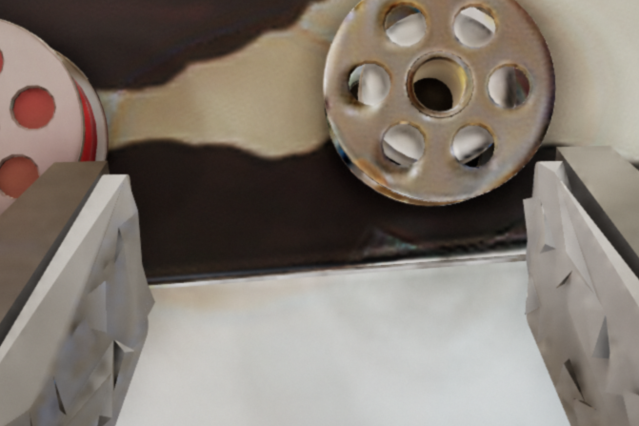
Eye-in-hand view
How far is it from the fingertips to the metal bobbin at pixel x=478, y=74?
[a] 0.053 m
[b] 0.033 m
b
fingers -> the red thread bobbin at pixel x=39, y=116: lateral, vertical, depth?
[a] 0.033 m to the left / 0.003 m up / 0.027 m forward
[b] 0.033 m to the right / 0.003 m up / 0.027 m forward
a
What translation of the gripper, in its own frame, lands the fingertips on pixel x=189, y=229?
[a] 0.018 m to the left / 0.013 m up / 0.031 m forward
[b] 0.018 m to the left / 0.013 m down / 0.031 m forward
b
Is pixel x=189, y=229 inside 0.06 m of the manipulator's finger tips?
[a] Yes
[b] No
a
